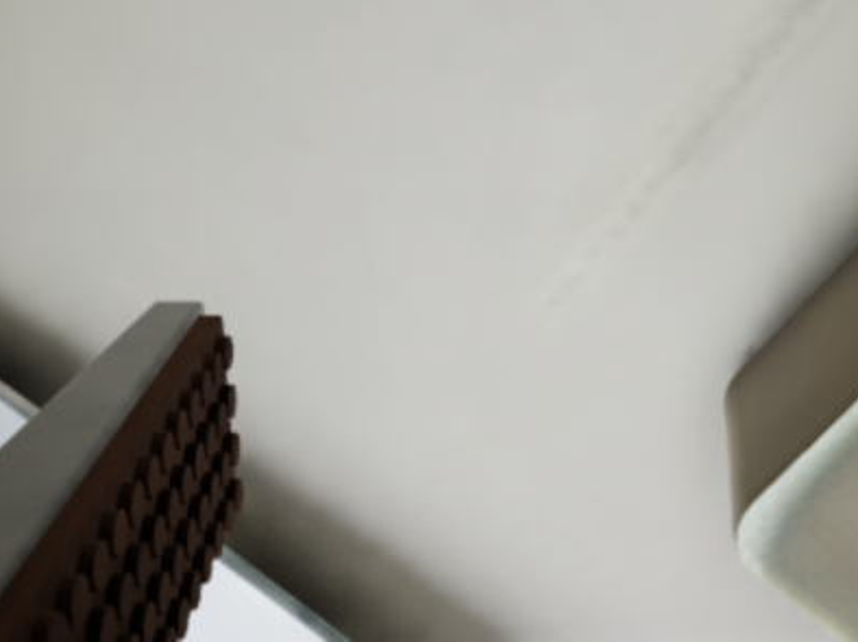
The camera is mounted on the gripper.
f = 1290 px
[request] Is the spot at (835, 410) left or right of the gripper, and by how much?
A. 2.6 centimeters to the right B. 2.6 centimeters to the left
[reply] A.
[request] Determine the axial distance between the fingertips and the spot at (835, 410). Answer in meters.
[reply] 0.017 meters
